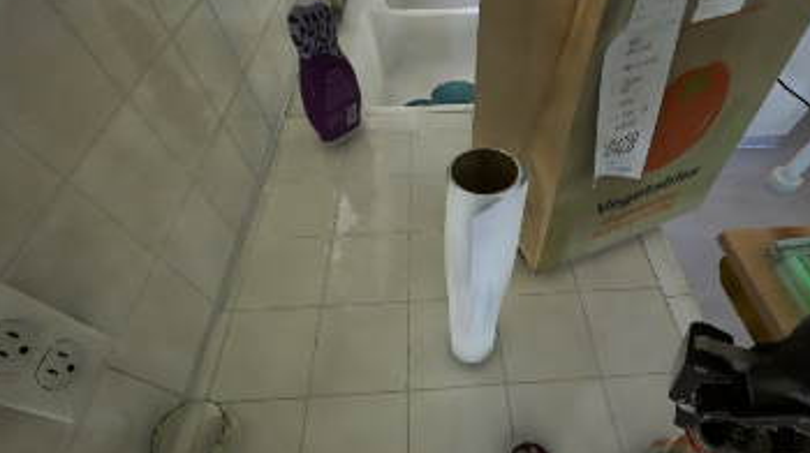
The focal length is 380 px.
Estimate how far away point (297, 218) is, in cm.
56.9
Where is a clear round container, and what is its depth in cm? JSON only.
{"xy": [172, 444], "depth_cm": 37.4}
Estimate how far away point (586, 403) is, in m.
0.42
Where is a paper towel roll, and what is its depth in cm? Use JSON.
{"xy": [489, 227], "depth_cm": 23.6}
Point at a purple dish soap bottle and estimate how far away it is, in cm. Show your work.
Location: (318, 33)
Opposite edges: (298, 65), (344, 54)
Span in the image = √((344 - 298)² + (65 - 54)²) = 47 px
Real span ≈ 6.9 cm
Depth = focal length × real span / span in the image = 380 × 6.9 / 47 = 55.8 cm
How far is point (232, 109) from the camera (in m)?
0.54
